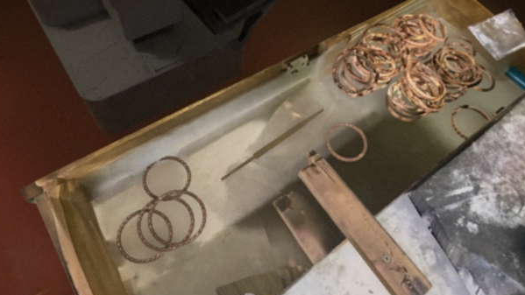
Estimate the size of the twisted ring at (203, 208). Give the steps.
Physical size ≈ 6.2 cm
Edges: (148, 218), (205, 218)
Size in pixels = 205 - 148 = 57 px
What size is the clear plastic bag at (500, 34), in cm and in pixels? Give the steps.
Physical size ≈ 6.8 cm
Edges: (482, 43), (521, 24)
Size in pixels = sqrt((521 - 482)^2 + (43 - 24)^2) = 43 px
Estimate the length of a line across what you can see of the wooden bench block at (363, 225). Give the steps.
Physical size ≈ 3.2 cm
Edges: (348, 239), (374, 217)
Size in pixels = sqrt((374 - 348)^2 + (239 - 217)^2) = 34 px
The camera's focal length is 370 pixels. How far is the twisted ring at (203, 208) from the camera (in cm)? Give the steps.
Depth = focal length * physical size / size in pixels = 370 * 6.2 / 57 = 40.2 cm
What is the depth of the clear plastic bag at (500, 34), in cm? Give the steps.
Depth = focal length * physical size / size in pixels = 370 * 6.8 / 43 = 58.5 cm
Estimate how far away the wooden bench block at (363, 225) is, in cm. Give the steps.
Depth = focal length * physical size / size in pixels = 370 * 3.2 / 34 = 34.8 cm
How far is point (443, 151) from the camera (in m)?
0.510
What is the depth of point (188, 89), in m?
1.132
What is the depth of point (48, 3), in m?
0.951
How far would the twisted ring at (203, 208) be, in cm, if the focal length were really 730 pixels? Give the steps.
Depth = focal length * physical size / size in pixels = 730 * 6.2 / 57 = 79.4 cm
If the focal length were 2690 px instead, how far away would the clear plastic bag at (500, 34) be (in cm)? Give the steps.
Depth = focal length * physical size / size in pixels = 2690 * 6.8 / 43 = 425.4 cm
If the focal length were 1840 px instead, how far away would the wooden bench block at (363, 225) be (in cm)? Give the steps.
Depth = focal length * physical size / size in pixels = 1840 * 3.2 / 34 = 173.2 cm
